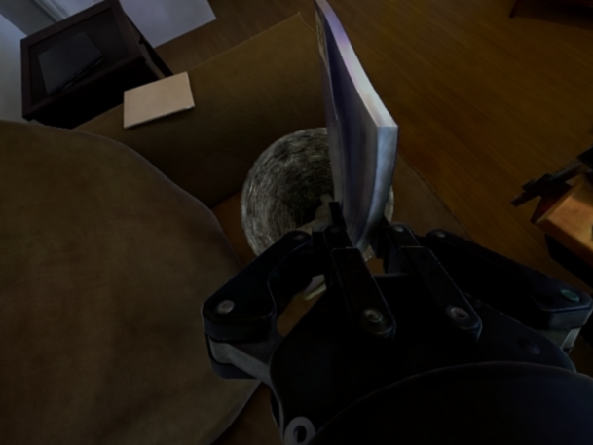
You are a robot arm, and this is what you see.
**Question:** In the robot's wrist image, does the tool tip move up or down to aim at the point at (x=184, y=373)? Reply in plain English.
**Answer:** In the camera picture, the jaws need to travel toward the point at (x=184, y=373) by going down.

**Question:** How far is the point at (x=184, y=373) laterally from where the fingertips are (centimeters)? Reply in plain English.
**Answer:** Laterally, the point at (x=184, y=373) lies away from the gripper tips by 22.6 centimetres to the left.

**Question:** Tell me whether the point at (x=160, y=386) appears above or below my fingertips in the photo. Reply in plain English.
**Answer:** The point at (x=160, y=386) appears below the fingertips in the photo.

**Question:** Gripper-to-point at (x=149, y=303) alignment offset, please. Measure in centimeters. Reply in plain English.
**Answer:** To line the gripper up with the point at (x=149, y=303), it should move 28.5 centimetres to the left and 23.0 centimetres down.

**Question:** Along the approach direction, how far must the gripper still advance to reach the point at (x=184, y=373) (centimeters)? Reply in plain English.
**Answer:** In the gripper's forward direction, the gap from the tips to the point at (x=184, y=373) measures 11.4 centimetres.

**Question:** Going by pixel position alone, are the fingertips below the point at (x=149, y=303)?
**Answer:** No.

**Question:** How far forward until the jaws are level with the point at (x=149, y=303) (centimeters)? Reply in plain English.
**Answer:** The axial distance from the jaws to the point at (x=149, y=303) is 16.2 centimetres.

